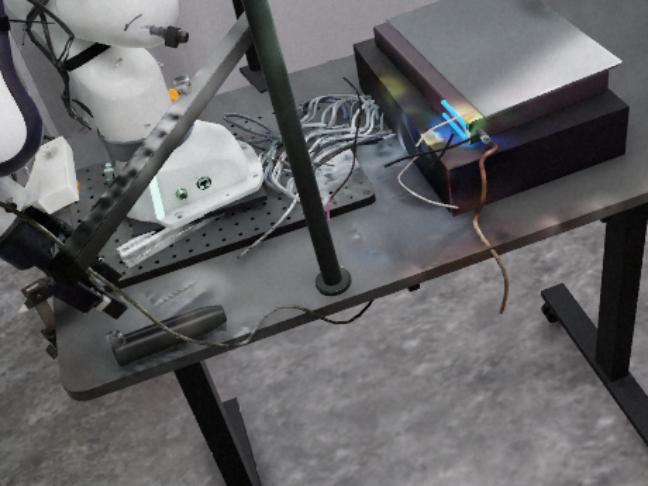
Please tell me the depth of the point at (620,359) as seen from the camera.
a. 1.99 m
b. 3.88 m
a
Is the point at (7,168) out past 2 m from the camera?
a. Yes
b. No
b
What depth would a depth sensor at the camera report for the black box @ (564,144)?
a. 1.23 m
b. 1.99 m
a
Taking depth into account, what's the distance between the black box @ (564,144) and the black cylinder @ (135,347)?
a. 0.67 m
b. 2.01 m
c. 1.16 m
a
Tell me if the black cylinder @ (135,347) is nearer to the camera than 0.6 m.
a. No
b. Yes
a
